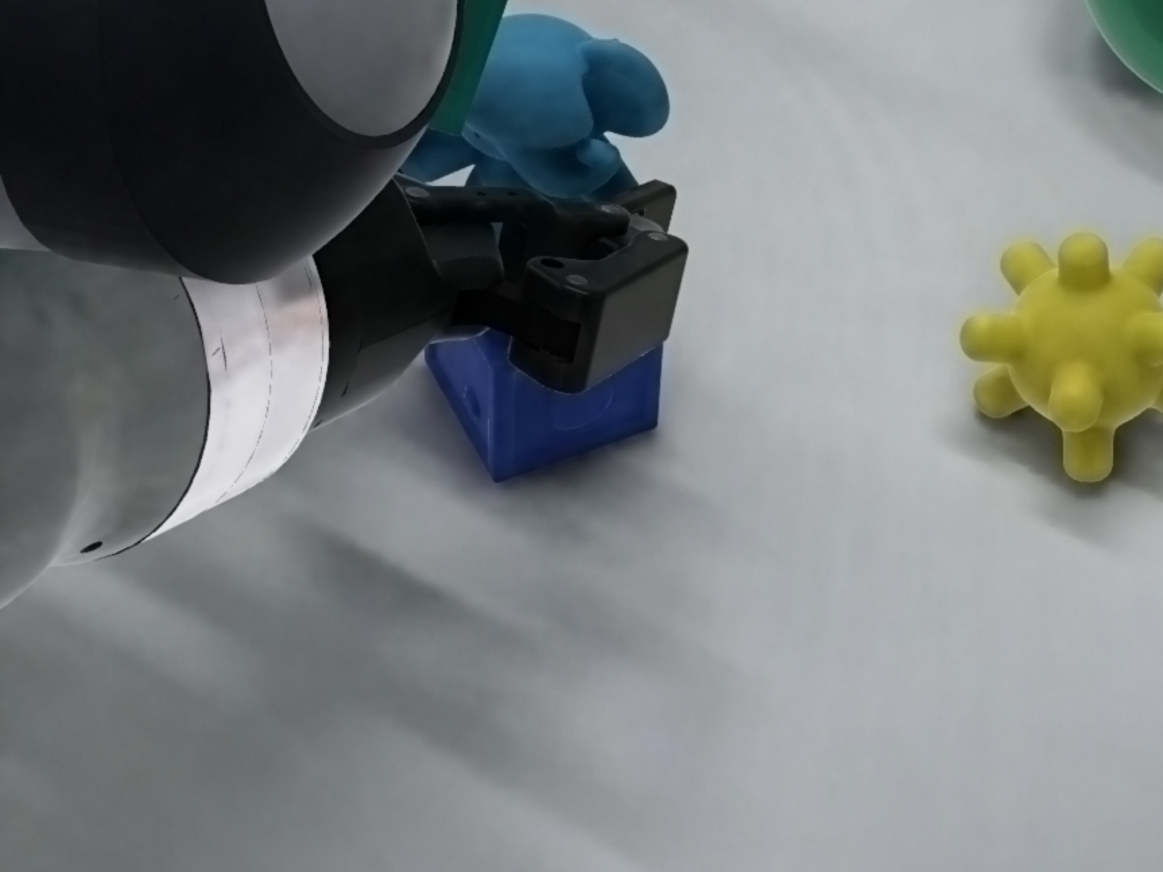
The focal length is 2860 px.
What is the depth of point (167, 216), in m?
0.468
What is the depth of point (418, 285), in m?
0.666
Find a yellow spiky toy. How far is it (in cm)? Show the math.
Pixel: (1092, 332)
Endpoints: (1057, 253), (1111, 468)
Apparent span = √((1111 - 1057)² + (468 - 253)²) = 222 px
Real span ≈ 6.8 cm
Distance = focal length · real span / apparent span = 2860 · 6.8 / 222 = 87.6 cm
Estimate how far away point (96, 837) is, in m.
0.752
